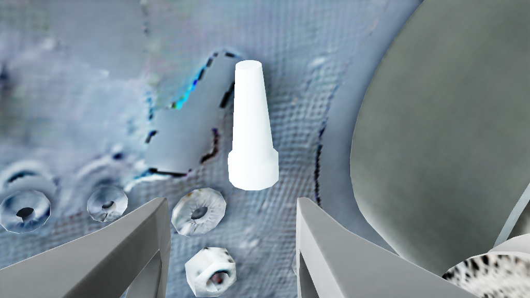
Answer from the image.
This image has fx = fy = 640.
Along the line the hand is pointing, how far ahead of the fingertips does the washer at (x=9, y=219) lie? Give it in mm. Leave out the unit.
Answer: 12
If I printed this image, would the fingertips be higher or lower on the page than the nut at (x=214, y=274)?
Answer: Higher.
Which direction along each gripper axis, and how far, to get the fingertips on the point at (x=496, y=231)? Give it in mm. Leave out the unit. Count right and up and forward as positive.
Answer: 71, -11, 11
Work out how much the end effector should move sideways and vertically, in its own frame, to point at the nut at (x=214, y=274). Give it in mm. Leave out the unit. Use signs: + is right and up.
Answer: -9, -49
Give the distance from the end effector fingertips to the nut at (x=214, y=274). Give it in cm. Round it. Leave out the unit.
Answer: 6
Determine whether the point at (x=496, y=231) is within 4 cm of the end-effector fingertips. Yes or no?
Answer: No.
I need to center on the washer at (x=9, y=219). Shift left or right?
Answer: left
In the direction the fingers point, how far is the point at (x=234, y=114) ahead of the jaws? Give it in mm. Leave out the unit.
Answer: 39
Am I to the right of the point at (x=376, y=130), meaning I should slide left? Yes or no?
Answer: No.
